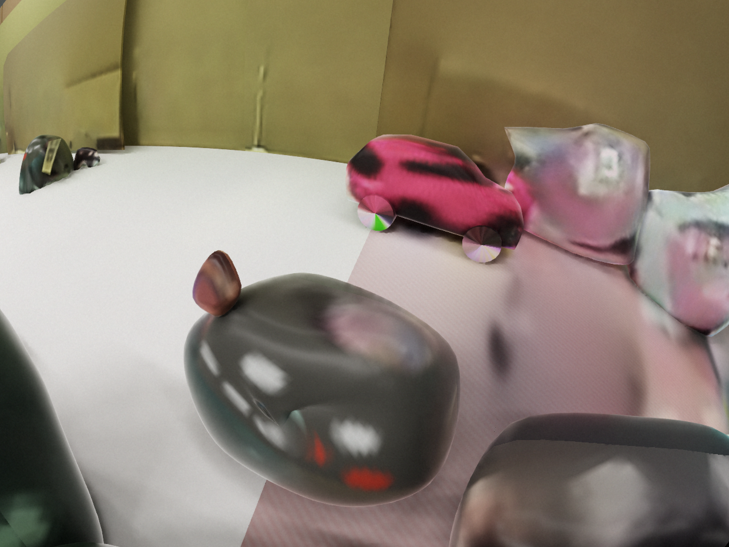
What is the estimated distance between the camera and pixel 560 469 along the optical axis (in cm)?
6.7

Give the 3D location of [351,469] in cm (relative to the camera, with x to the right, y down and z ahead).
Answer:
(-0.5, 8.2, 11.5)

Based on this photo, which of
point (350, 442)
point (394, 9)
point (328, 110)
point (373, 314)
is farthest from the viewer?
point (328, 110)

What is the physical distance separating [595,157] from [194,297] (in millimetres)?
521

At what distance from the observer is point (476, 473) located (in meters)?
0.085

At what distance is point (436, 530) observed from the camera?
149 mm

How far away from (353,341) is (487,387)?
0.172m

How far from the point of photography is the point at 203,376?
0.469ft

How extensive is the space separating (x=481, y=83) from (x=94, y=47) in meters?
1.058

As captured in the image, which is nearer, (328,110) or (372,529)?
(372,529)

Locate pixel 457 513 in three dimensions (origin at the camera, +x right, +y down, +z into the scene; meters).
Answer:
(0.030, 0.077, 0.078)

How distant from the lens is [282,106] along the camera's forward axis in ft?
1.978

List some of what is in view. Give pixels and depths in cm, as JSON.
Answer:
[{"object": "red toy car", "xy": [439, 184], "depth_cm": 36.5}, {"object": "filled plastic bag", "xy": [557, 188], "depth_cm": 40.8}]

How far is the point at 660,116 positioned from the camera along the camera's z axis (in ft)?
1.296

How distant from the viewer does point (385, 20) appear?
458 millimetres

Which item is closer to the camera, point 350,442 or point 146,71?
point 350,442

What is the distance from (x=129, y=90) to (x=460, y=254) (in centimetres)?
99.1

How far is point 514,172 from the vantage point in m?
0.457
